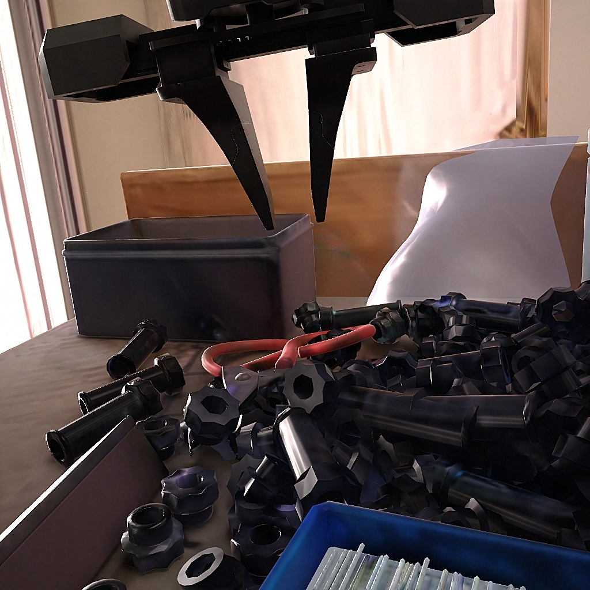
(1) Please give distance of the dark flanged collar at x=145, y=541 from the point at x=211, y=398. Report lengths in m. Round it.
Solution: It's about 0.05 metres.
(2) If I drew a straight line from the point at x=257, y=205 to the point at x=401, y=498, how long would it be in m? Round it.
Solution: 0.16 metres or so.
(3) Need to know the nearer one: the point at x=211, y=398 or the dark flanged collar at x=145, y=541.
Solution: The dark flanged collar at x=145, y=541 is closer to the camera.
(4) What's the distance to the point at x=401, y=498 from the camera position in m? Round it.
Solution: The point at x=401, y=498 sits about 0.17 metres away.
